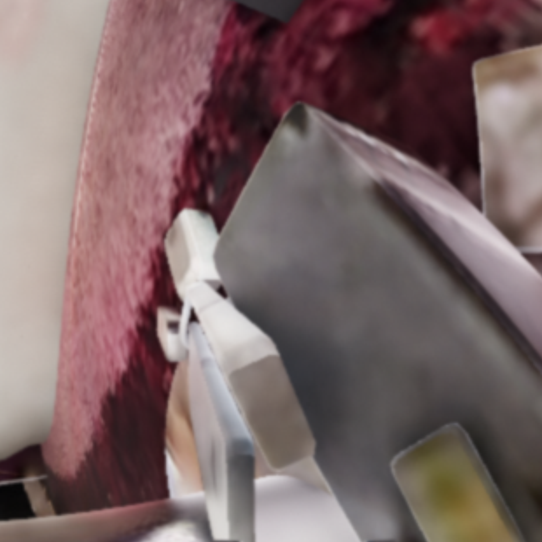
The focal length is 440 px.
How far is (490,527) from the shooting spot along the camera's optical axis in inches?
3.20

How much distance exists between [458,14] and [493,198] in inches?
3.85

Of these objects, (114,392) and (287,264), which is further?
(114,392)

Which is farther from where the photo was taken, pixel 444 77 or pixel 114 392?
pixel 114 392

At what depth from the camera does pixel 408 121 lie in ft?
0.657

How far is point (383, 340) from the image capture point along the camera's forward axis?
11.7 centimetres

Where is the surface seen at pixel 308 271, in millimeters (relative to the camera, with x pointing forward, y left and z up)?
(143, -12, 0)

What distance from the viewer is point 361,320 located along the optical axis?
0.408 ft

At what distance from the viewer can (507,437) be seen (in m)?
0.085

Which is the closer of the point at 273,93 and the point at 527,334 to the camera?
the point at 527,334

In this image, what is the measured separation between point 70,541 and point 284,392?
0.131 meters

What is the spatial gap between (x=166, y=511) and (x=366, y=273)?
0.158m

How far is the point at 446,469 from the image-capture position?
0.306 feet

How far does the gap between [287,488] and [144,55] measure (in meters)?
0.510

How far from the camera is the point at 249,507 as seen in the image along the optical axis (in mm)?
112

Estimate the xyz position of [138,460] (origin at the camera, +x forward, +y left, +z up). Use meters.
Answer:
(0.489, 0.167, -0.233)

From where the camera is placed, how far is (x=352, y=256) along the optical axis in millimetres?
128
